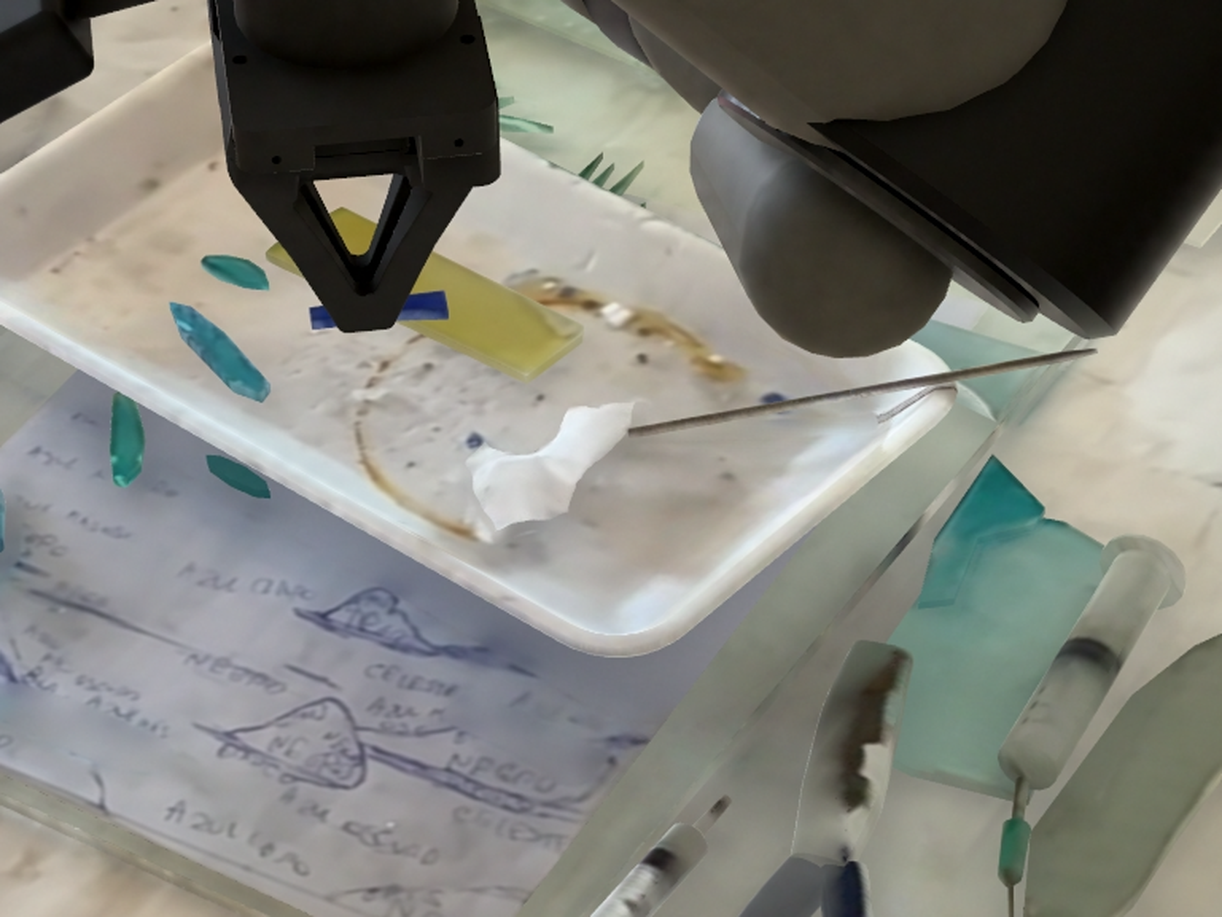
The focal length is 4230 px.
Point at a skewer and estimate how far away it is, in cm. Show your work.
Location: (1009, 366)
Opposite edges: (628, 433), (1097, 350)
Span in the image = sqrt((1097 - 628)^2 + (433 - 350)^2) = 476 px
Physical span ≈ 12.8 cm
Depth = focal length * physical span / span in the image = 4230 * 12.8 / 476 = 113.7 cm
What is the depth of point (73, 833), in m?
1.047
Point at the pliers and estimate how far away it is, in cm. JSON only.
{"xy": [848, 790], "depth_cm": 103.2}
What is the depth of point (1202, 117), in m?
0.660
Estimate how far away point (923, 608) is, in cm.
110.3
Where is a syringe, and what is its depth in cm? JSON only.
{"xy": [1106, 629], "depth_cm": 107.2}
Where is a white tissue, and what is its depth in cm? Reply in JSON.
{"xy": [521, 479], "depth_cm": 112.4}
